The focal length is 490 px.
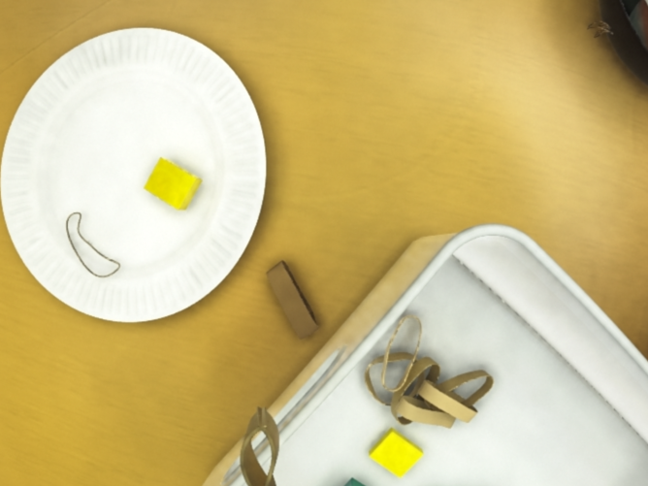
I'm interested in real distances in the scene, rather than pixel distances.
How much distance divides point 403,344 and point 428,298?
0.127ft

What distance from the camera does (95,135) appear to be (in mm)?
351

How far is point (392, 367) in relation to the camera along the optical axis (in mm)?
349

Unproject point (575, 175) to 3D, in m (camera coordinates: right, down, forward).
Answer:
(0.192, -0.054, 0.338)

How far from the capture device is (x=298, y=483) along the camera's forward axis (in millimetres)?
358

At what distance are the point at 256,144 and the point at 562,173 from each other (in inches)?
8.94

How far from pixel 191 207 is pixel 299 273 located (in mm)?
93

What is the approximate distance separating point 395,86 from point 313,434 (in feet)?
0.878

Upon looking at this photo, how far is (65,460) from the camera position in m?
0.372

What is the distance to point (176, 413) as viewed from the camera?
14.30 inches

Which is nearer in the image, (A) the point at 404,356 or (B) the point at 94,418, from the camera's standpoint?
(A) the point at 404,356

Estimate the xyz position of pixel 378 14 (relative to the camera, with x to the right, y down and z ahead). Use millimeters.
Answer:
(42, -172, 338)

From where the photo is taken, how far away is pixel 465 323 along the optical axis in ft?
1.131

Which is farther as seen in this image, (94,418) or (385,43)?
(94,418)

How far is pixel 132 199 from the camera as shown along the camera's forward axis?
35.3 cm

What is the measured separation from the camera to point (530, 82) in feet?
1.101

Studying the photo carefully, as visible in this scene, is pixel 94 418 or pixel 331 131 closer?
pixel 331 131

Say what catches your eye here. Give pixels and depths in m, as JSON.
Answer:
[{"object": "thick rubber band", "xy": [454, 407], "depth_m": 0.317}, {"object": "yellow block", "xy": [394, 446], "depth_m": 0.343}, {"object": "white paper plate", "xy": [86, 108], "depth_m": 0.350}]
